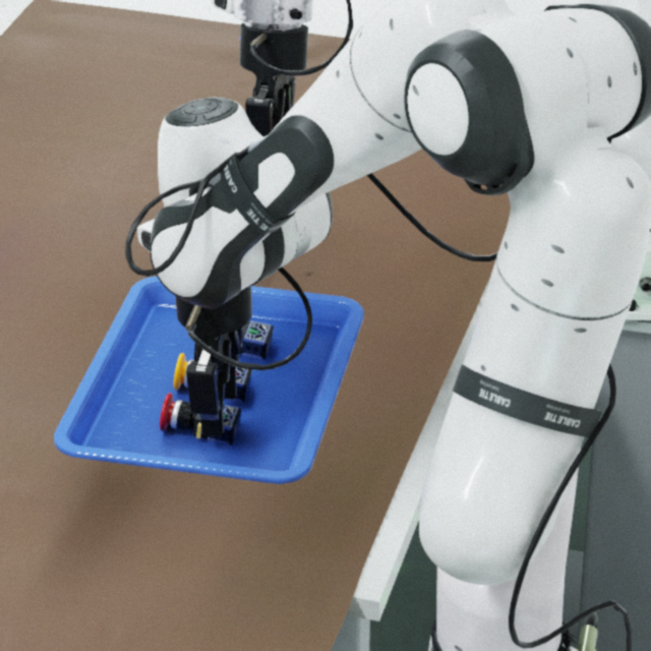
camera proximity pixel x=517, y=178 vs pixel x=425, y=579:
pixel x=517, y=178
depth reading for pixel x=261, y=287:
2.3 m
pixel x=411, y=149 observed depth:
1.7 m
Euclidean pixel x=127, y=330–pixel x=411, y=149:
0.6 m
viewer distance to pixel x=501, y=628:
1.7 m
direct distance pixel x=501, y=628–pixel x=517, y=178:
0.4 m
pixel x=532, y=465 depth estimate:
1.6 m
